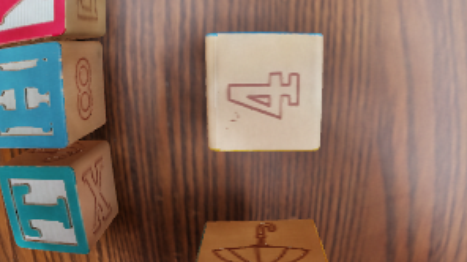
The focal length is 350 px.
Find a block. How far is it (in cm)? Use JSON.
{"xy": [284, 92], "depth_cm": 8.5}
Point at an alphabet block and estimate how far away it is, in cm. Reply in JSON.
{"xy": [81, 175], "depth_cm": 9.6}
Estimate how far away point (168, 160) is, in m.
0.122
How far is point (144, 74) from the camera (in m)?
0.113
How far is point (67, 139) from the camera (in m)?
0.088
